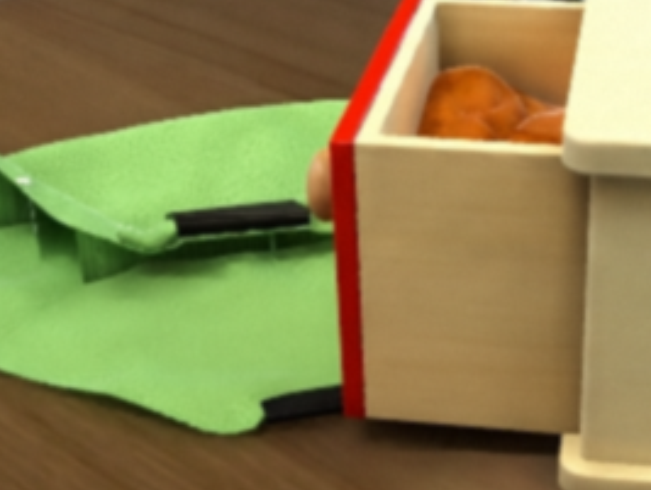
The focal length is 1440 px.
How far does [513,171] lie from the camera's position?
36.9 centimetres

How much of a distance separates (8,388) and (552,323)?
0.175 meters

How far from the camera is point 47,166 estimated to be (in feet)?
1.883

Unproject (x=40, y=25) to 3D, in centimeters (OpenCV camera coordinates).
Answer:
(-14.2, -11.0, 73.5)

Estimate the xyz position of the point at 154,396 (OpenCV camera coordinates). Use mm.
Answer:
(-51, 45, 442)

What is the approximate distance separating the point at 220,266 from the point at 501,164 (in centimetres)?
16.5

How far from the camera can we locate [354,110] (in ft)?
1.284

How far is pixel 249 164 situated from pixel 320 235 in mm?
56

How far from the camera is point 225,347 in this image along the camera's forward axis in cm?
47.0

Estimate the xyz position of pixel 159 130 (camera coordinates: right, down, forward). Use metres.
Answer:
(-0.066, -0.046, 0.580)

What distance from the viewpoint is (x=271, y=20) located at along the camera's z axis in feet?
2.390

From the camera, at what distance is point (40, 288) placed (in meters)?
0.502

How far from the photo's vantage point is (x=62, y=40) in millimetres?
716

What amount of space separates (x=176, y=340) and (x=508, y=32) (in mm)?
147

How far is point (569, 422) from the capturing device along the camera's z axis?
0.403 meters

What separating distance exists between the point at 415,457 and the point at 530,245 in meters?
0.077

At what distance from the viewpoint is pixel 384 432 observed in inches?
16.82
